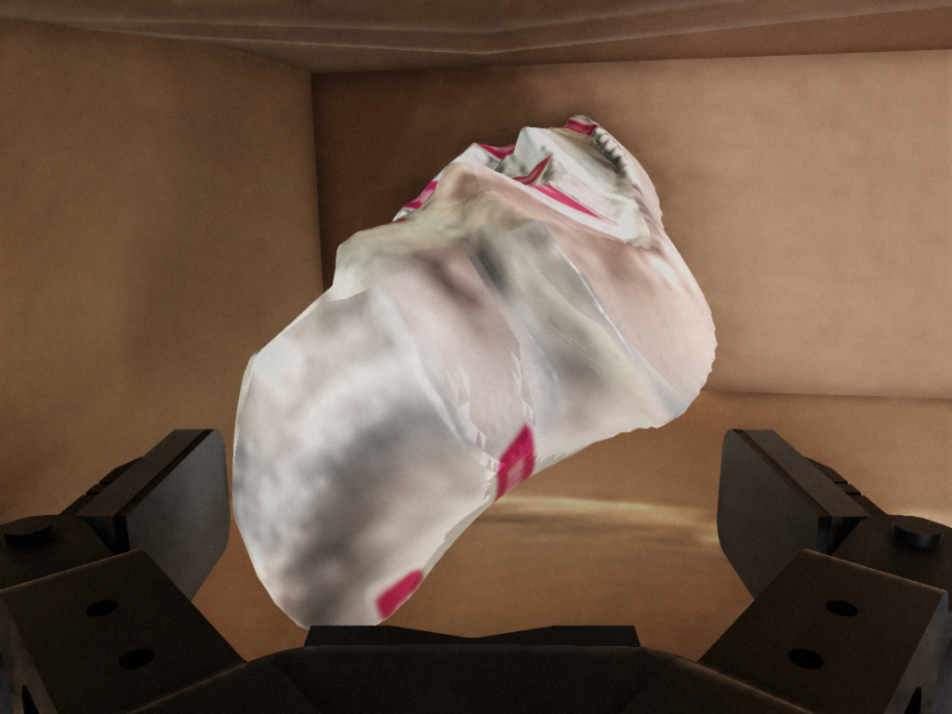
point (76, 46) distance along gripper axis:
19 millimeters
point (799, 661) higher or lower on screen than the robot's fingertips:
lower
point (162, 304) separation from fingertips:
81 millimeters
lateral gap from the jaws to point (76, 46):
72 millimeters to the left
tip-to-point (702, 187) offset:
71 millimeters to the right, then 48 millimeters up, then 115 millimeters forward
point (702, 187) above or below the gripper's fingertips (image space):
above
